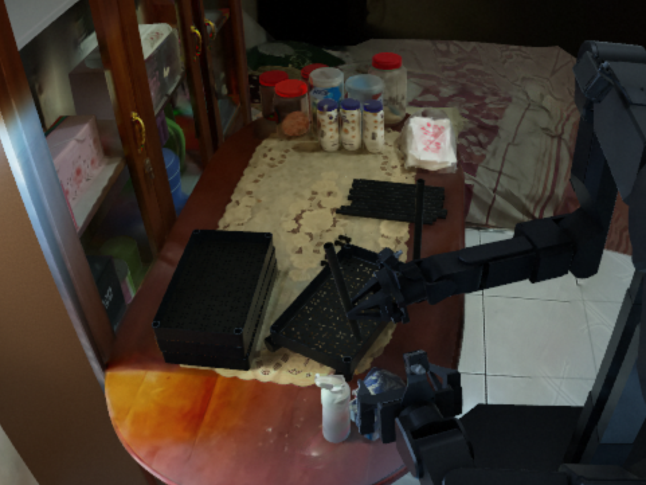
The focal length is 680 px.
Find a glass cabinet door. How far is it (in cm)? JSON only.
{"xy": [39, 157], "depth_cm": 107.0}
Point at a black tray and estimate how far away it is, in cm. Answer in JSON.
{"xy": [179, 277], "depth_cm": 145.4}
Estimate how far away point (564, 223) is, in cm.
128.9
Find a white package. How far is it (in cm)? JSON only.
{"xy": [419, 152], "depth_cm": 185.6}
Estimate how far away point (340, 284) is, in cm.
116.3
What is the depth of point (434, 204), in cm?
173.1
